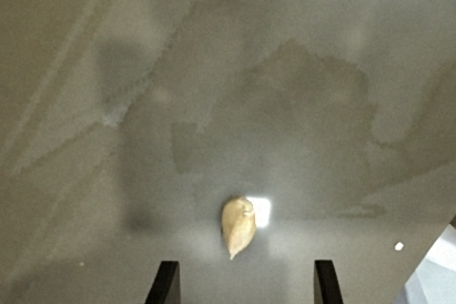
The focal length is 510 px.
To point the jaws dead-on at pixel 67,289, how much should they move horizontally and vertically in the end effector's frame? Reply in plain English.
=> It's 9.7 cm to the left and 4.0 cm down.
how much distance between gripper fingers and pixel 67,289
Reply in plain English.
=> About 12.4 cm from pixel 67,289.
